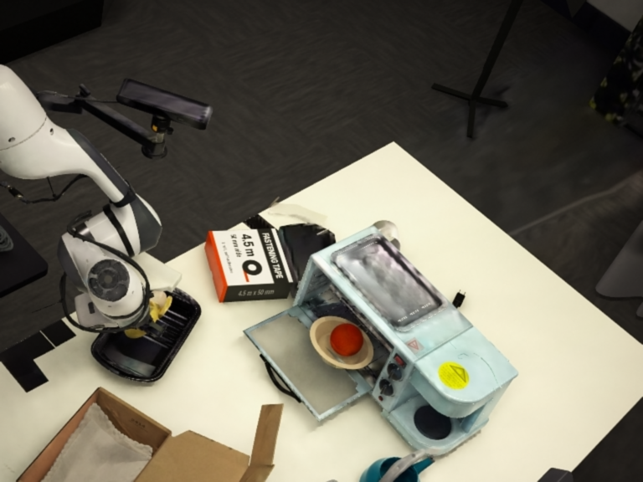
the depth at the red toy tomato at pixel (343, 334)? roughly 2.02 meters
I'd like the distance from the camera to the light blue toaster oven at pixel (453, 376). roughly 1.89 meters
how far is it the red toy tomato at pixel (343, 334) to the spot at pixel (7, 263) roughly 0.74 meters
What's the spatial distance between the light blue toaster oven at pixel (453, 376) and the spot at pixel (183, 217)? roughly 1.67 meters
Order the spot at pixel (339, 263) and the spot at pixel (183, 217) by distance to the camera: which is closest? the spot at pixel (339, 263)
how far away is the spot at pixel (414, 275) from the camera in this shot roughly 2.05 meters
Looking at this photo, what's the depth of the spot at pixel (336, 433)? roughly 1.99 meters
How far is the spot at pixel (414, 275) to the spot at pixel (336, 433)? roughly 0.36 meters
